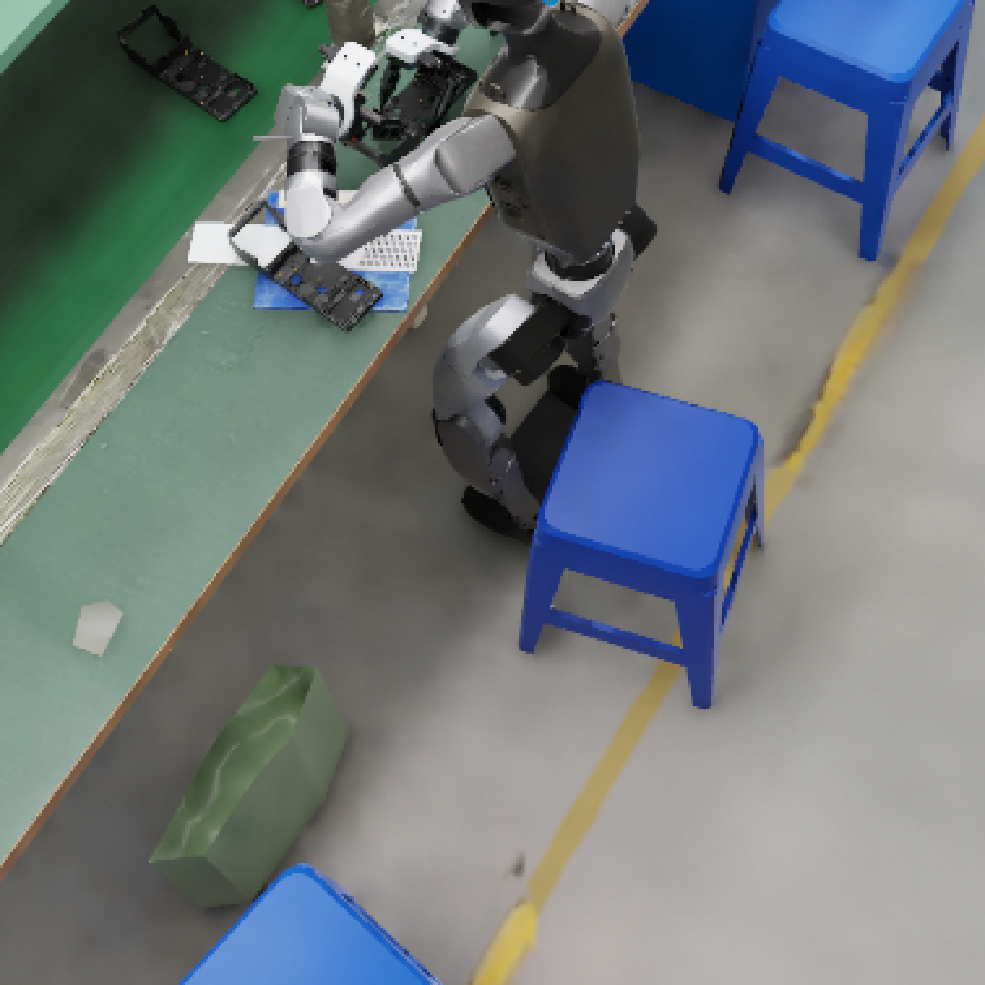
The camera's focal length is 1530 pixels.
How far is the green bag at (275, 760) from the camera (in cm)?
225.5
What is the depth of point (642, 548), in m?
2.18
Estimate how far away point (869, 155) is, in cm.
268.9
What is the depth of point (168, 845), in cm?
215.2
